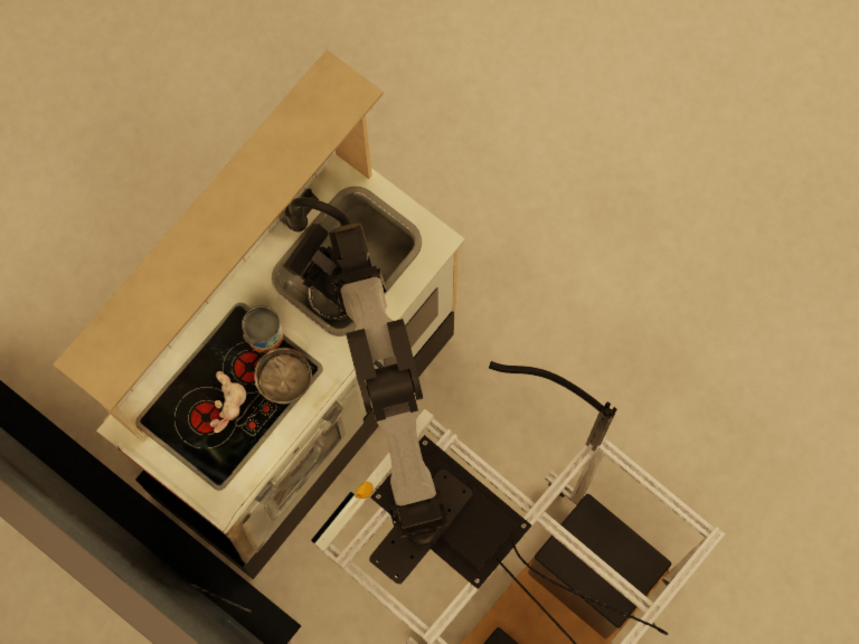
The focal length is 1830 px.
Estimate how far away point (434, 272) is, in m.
3.19
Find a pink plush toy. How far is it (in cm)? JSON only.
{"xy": [233, 390], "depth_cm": 310.3}
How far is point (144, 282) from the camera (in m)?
2.74
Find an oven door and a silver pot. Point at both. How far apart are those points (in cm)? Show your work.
Oven door: at (348, 420), depth ≈ 341.6 cm
Silver pot: at (290, 379), depth ≈ 313.7 cm
Gap across the image ≈ 12.3 cm
Depth gap = 341.6 - 313.7 = 27.9 cm
Total distance = √(gap across the image² + depth gap²) = √(12.3² + 27.9²) = 30.5 cm
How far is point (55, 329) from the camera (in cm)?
386.9
